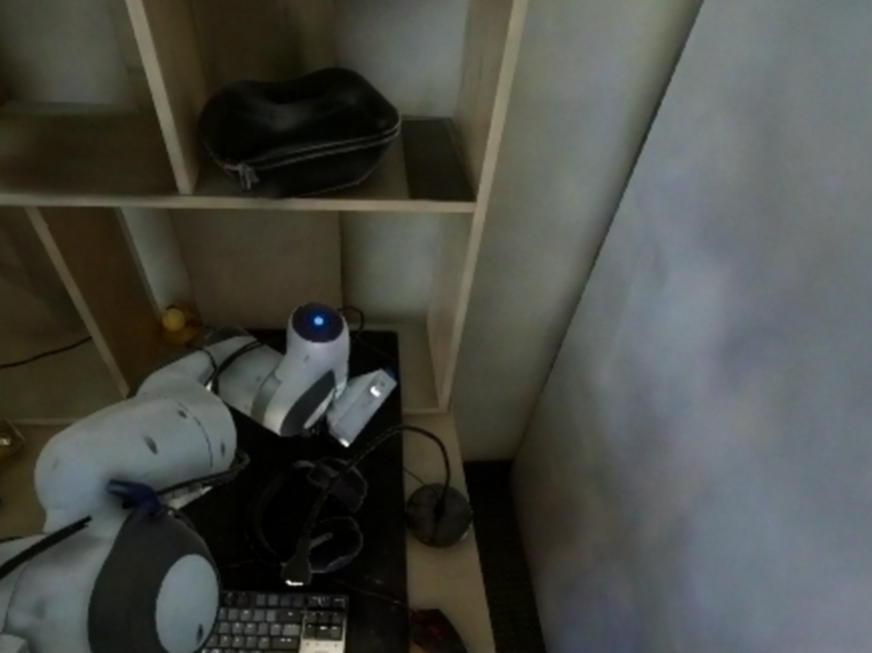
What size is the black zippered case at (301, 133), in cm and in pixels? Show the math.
Physical size ≈ 24.9 cm
Edges: (203, 148), (400, 120)
Apparent size = sqrt((400 - 203)^2 + (148 - 120)^2) = 199 px
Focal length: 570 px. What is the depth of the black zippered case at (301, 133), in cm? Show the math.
Distance from the camera = focal length * physical size / apparent size = 570 * 24.9 / 199 = 71.3 cm
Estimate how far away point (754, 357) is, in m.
0.764
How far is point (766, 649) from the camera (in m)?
0.755
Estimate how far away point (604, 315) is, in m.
1.206
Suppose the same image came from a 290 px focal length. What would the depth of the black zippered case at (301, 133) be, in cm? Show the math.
Distance from the camera = focal length * physical size / apparent size = 290 * 24.9 / 199 = 36.3 cm
